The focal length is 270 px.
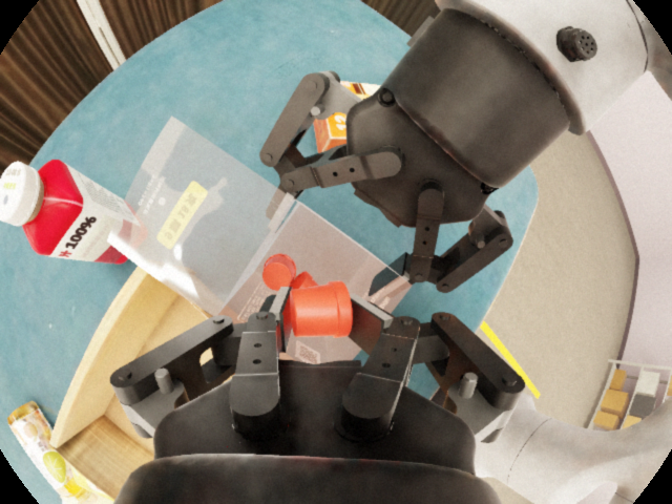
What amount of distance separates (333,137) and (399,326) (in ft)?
0.74

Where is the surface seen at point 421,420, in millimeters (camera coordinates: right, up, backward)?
(22, -43, -56)

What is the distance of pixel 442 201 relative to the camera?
116 millimetres

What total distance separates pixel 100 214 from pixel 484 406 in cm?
26.3

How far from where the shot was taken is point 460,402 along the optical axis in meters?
0.07

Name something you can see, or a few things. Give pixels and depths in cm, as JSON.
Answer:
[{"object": "red juice bottle", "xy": [70, 216], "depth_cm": 12.1}, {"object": "red tapered container", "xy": [280, 270], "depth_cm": 21.6}]

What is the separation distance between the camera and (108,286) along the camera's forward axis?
24.0cm

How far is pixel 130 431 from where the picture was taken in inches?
8.67

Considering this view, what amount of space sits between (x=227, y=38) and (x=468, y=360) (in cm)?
48.4

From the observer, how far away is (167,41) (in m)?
0.28

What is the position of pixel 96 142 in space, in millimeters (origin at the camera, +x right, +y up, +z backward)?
(-331, 151, -242)

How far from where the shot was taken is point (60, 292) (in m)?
0.21

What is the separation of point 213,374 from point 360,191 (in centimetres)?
11.2

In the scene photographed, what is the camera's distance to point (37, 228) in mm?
100

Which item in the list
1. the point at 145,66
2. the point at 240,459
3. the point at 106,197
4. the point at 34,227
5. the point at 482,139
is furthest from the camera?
the point at 145,66

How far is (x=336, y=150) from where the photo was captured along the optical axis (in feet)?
0.47

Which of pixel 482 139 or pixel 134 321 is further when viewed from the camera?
pixel 134 321

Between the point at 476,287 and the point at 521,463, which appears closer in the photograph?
the point at 521,463
